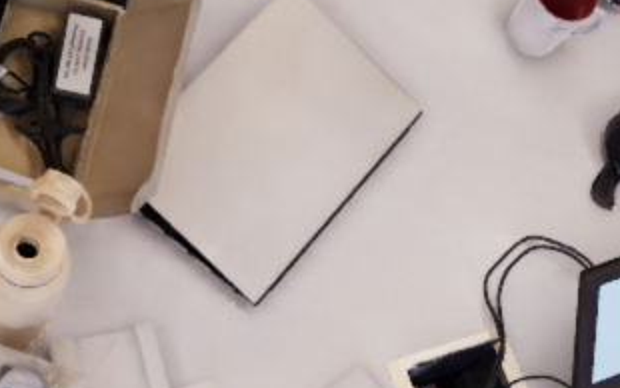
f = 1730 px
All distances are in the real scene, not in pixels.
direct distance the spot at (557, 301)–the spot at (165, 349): 0.49 meters
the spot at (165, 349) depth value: 1.92 meters
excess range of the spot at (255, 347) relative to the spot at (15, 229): 0.28 meters
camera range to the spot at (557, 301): 2.08 meters
